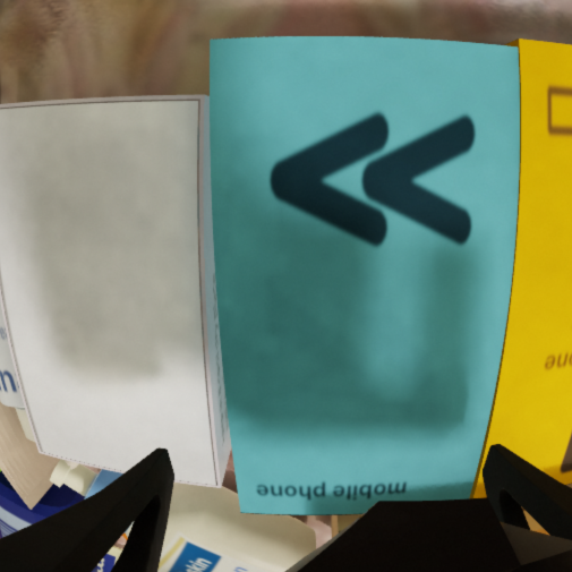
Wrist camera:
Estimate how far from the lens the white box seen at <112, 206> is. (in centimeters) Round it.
14 centimeters.
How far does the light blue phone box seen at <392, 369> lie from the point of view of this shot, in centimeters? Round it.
14 centimeters.
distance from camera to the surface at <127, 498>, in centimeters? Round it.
10 centimeters.
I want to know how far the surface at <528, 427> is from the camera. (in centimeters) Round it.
14 centimeters.
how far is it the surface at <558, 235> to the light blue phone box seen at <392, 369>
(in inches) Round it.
3 inches.
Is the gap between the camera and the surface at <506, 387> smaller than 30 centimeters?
Yes.
